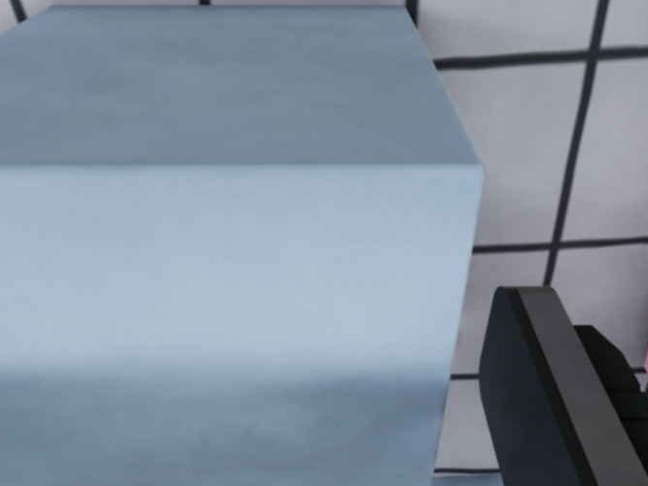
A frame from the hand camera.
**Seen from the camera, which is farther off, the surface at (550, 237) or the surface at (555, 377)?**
The surface at (550, 237)

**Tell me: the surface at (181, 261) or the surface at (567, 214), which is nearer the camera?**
The surface at (181, 261)

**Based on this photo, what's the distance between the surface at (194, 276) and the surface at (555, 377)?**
About 1.6 inches

